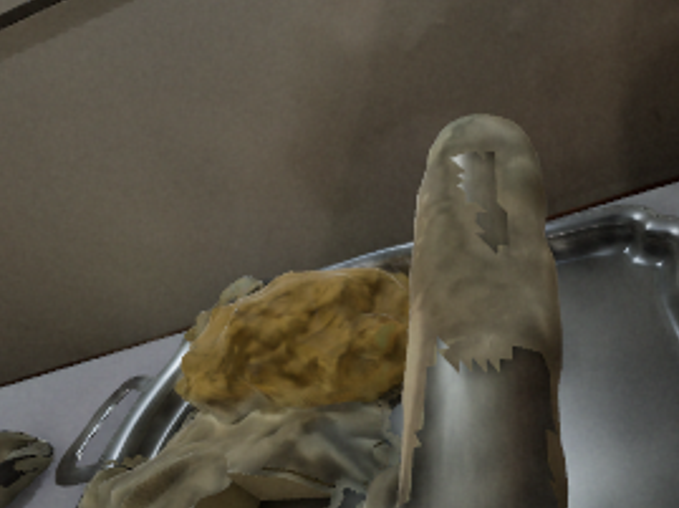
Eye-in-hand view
What's the depth to the surface at (627,44)? Answer: Somewhere near 125.7 cm.
what's the real distance the silver metal utensil near (458,456) to the surface at (243,281) Answer: The distance is about 43.7 cm.
How far off is the surface at (243,281) from whoever took this picture? Answer: Close to 53.4 cm.
